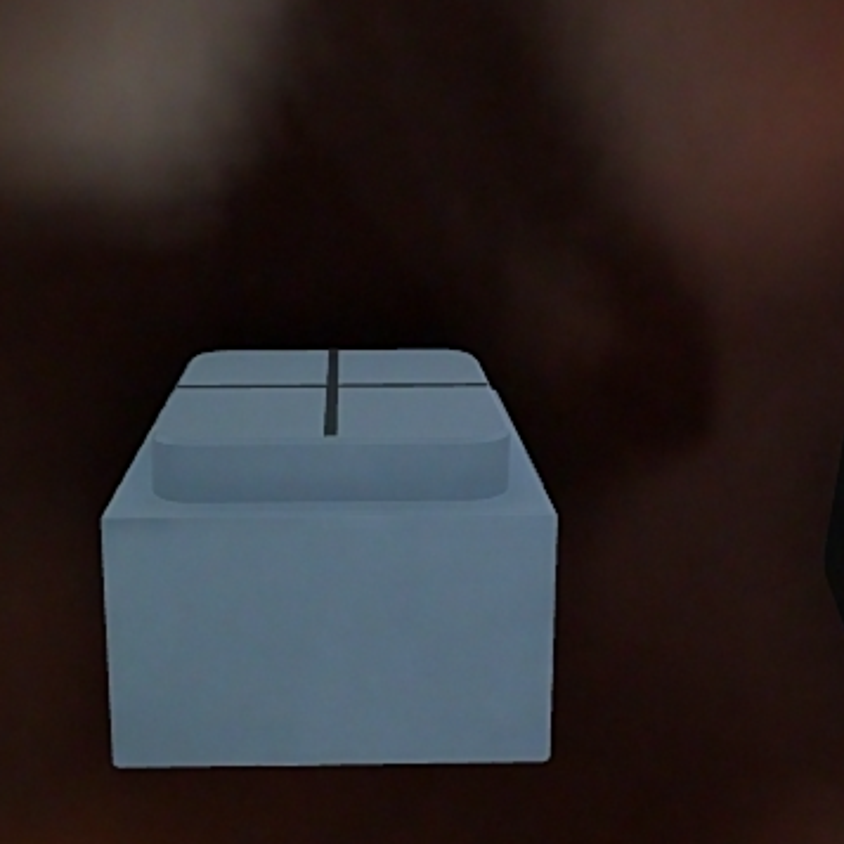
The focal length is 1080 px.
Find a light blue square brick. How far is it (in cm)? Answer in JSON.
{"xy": [334, 495], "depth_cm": 7.7}
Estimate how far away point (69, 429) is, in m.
0.107
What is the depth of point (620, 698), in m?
0.113
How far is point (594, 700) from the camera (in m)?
0.113
